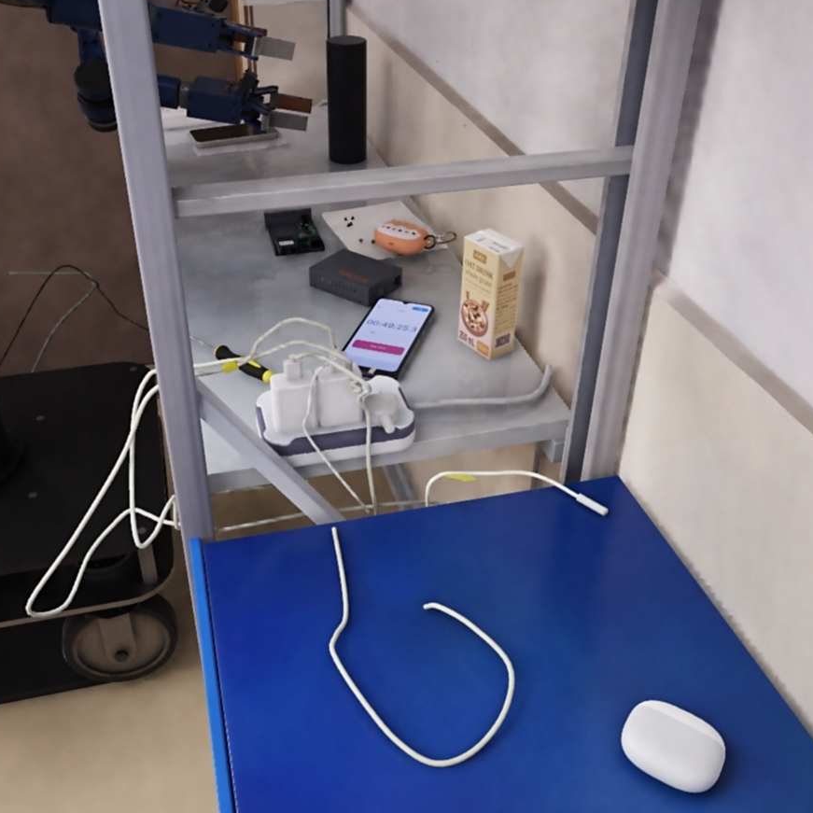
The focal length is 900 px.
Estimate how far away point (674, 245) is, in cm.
75.0
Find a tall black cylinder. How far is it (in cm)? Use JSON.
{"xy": [344, 112], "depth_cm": 146.5}
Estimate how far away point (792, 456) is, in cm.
61.6
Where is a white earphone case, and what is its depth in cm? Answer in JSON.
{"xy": [665, 751], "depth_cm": 58.4}
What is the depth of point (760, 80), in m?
0.62
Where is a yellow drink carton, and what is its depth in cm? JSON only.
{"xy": [485, 264], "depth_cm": 95.0}
